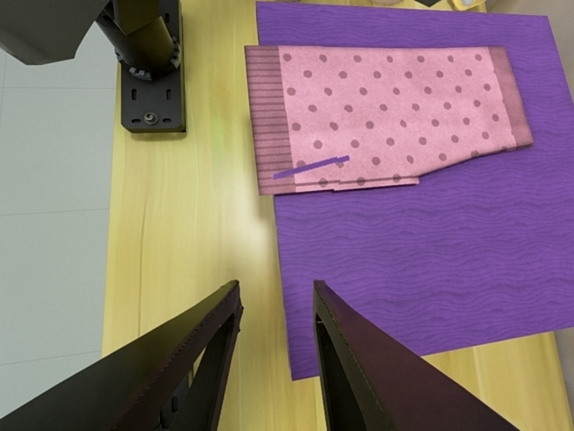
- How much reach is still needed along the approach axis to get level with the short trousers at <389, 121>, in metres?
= 0.144
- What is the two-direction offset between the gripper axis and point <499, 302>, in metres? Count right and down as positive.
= 0.209, 0.082
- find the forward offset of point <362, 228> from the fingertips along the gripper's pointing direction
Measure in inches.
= 3.9
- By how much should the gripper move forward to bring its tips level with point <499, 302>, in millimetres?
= 82
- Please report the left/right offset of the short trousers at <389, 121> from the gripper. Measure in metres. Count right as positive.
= 0.104
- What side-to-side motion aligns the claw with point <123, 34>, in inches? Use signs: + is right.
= -6.2
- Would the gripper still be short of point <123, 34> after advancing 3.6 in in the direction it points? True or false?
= True
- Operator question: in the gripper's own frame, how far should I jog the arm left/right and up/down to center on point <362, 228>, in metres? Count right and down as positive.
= 0.075, 0.013
